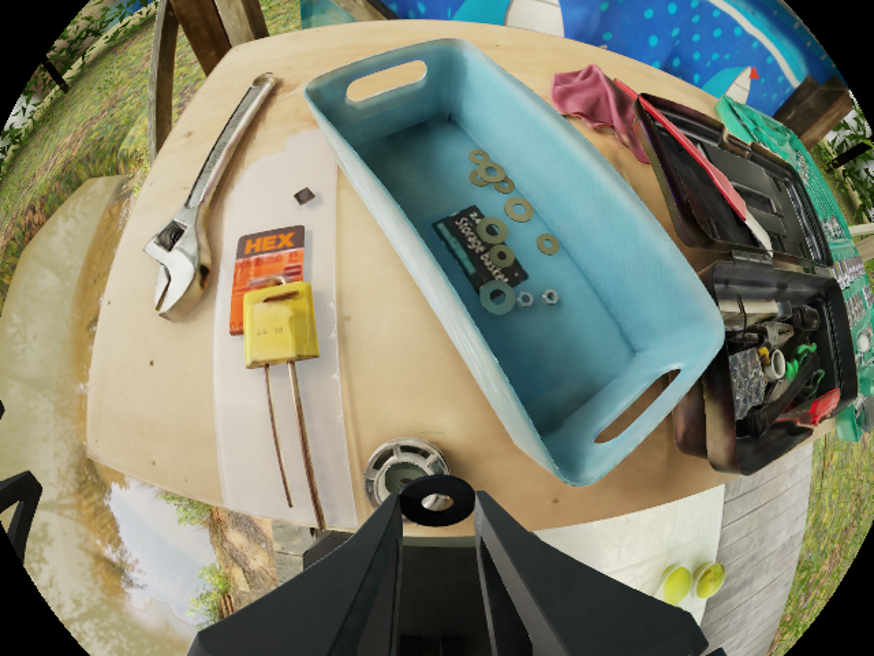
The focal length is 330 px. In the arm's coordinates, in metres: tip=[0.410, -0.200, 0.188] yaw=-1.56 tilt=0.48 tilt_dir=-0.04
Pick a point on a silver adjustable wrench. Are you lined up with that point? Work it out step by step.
Silver adjustable wrench: pixel (174, 287)
Spot straight below the gripper: (431, 464)
Error right in the picture ≈ -0.187 m
Error up in the picture ≈ 0.114 m
Picture right, in the arm's axes = (cos(yaw), sin(yaw)) = (cos(-1.56), sin(-1.56)) = (0.011, -1.000)
Picture up, in the arm's axes = (-sin(yaw), cos(yaw)) = (1.000, 0.011)
Move = error right × picture right + error up × picture up = -0.187 × (0.011, -1.000) + 0.114 × (1.000, 0.011) = (0.112, 0.188) m
Goal = tip + move = (0.410, -0.200) + (0.112, 0.188) = (0.522, -0.012) m
Distance to move = √(0.112² + 0.188²) = 0.219 m
Lined up (within 0.02 m)? 0.219 ≥ 0.02, so no
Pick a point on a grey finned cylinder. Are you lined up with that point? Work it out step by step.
Grey finned cylinder: pixel (406, 453)
Spot straight below the gripper: (431, 464)
Error right in the picture ≈ -0.014 m
Error up in the picture ≈ 0.008 m
Picture right, in the arm's axes = (cos(yaw), sin(yaw)) = (cos(-1.56), sin(-1.56)) = (0.011, -1.000)
Picture up, in the arm's axes = (-sin(yaw), cos(yaw)) = (1.000, 0.011)
Move = error right × picture right + error up × picture up = -0.014 × (0.011, -1.000) + 0.008 × (1.000, 0.011) = (0.008, 0.014) m
Goal = tip + move = (0.410, -0.200) + (0.008, 0.014) = (0.418, -0.186) m
Distance to move = √(0.008² + 0.014²) = 0.016 m
Lined up (within 0.02 m)? 0.016 < 0.02, so yes
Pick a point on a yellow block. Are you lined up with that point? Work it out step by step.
Yellow block: pixel (288, 306)
Spot straight below the gripper: (431, 464)
Error right in the picture ≈ -0.083 m
Error up in the picture ≈ 0.094 m
Picture right, in the arm's axes = (cos(yaw), sin(yaw)) = (cos(-1.56), sin(-1.56)) = (0.011, -1.000)
Picture up, in the arm's axes = (-sin(yaw), cos(yaw)) = (1.000, 0.011)
Move = error right × picture right + error up × picture up = -0.083 × (0.011, -1.000) + 0.094 × (1.000, 0.011) = (0.093, 0.084) m
Goal = tip + move = (0.410, -0.200) + (0.093, 0.084) = (0.503, -0.116) m
Distance to move = √(0.093² + 0.084²) = 0.125 m
Lined up (within 0.02 m)? 0.125 ≥ 0.02, so no
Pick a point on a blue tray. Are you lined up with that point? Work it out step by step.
Blue tray: pixel (638, 271)
Spot straight below the gripper: (431, 464)
Error right in the picture ≈ 0.127 m
Error up in the picture ≈ 0.104 m
Picture right, in the arm's axes = (cos(yaw), sin(yaw)) = (cos(-1.56), sin(-1.56)) = (0.011, -1.000)
Picture up, in the arm's axes = (-sin(yaw), cos(yaw)) = (1.000, 0.011)
Move = error right × picture right + error up × picture up = 0.127 × (0.011, -1.000) + 0.104 × (1.000, 0.011) = (0.105, -0.126) m
Goal = tip + move = (0.410, -0.200) + (0.105, -0.126) = (0.515, -0.326) m
Distance to move = √(0.105² + (-0.126)²) = 0.164 m
Lined up (within 0.02 m)? 0.164 ≥ 0.02, so no
